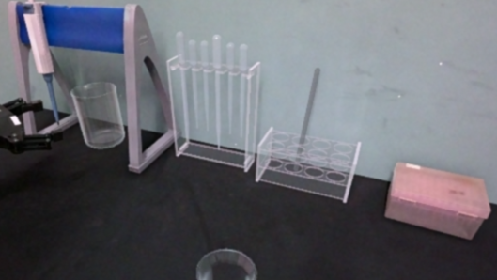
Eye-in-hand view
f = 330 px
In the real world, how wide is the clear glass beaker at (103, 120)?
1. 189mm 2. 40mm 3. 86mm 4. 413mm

3

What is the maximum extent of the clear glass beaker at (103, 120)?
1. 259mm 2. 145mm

2

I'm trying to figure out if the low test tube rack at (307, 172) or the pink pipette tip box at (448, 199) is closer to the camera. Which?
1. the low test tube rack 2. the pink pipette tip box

2

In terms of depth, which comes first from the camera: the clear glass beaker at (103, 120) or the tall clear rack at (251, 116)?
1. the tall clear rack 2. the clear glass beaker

1

